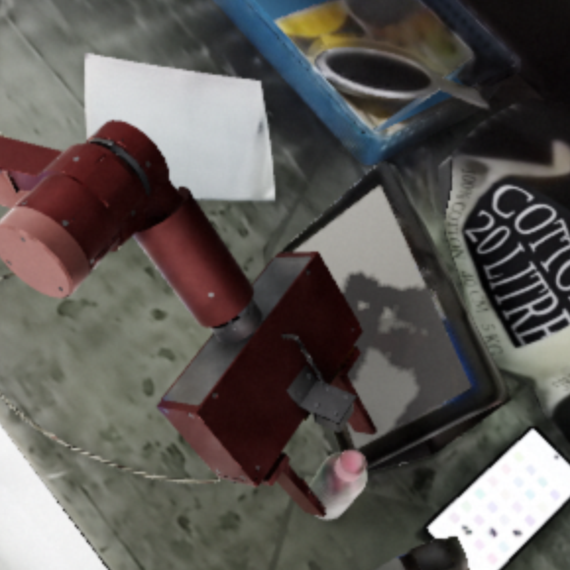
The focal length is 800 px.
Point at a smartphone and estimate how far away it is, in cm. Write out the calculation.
Position in the image: (496, 539)
Endpoints: (475, 477), (536, 538)
Size in the image = √((536 − 475)² + (538 − 477)²) = 86 px
Actual size ≈ 8.0 cm
Depth = focal length × actual size / size in the image = 800 × 8.0 / 86 = 74.4 cm
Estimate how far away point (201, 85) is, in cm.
89.8
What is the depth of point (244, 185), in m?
0.855
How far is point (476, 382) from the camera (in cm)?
66.6
